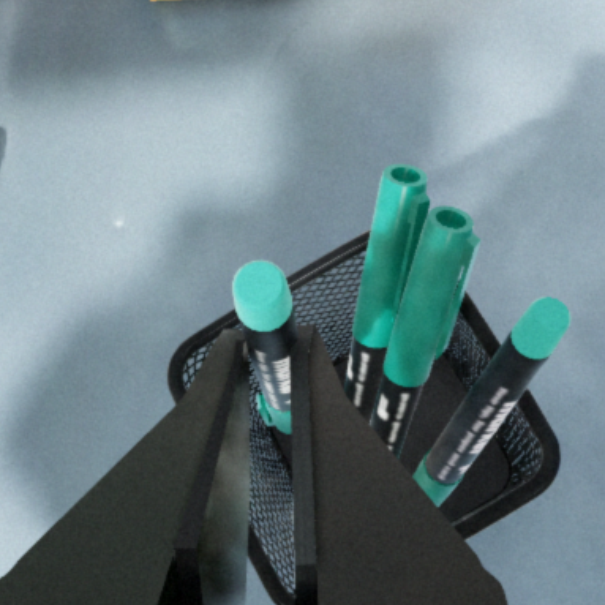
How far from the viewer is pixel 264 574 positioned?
0.636 feet

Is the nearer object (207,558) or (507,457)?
(207,558)

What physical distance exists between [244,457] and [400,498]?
46 millimetres

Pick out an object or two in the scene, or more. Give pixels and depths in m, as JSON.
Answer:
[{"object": "green-capped black pen", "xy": [277, 313], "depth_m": 0.125}]

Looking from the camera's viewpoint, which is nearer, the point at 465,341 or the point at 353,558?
the point at 353,558

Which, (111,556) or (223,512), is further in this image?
(223,512)

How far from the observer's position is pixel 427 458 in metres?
0.233

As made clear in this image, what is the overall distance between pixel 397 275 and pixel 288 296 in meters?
0.083

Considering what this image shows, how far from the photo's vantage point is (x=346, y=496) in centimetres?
11.1

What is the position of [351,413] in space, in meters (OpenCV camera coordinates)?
(0.008, 0.018, 0.130)

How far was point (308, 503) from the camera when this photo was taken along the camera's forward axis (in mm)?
110

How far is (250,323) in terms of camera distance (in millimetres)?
129

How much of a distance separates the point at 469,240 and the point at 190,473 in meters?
0.096

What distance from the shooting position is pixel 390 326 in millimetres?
216

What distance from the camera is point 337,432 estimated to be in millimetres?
125

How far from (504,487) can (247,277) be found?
184 millimetres

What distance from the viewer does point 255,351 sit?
14.8cm

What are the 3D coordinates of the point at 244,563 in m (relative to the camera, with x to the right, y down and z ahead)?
(-0.011, 0.048, 0.147)
